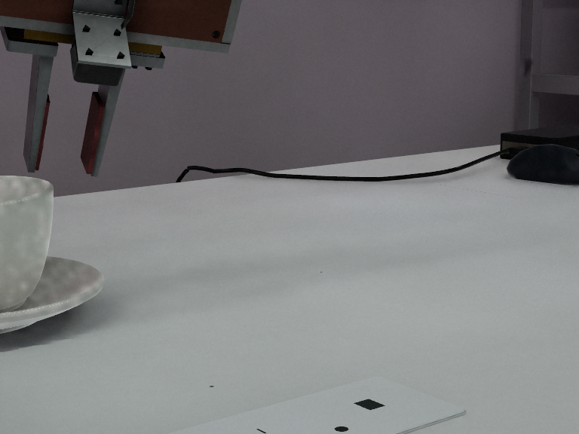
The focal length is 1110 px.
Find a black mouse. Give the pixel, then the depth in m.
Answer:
[525, 163], 1.118 m

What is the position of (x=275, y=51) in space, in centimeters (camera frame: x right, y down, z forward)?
(-3.2, -38.4, 258.6)

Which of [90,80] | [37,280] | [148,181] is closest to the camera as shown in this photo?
[90,80]

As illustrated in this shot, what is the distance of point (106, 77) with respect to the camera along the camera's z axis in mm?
565

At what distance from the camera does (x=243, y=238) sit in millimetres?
848

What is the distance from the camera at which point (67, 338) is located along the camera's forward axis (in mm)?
595

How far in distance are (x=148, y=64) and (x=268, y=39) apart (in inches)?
78.47

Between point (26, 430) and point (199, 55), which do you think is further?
point (199, 55)

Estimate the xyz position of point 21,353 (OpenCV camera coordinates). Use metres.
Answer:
(-0.137, 0.070, 0.571)

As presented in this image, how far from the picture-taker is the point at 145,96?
7.844 feet

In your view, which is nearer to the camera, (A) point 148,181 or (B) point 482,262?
(B) point 482,262

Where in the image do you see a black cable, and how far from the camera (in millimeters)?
[222,171], 1165 millimeters

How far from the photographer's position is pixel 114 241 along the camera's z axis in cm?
84.0

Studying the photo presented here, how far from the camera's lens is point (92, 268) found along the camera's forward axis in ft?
2.180

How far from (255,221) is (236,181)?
8.53 inches

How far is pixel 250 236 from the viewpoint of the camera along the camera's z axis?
2.809 feet

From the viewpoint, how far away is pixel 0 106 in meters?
2.194

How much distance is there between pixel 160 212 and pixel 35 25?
0.399 meters
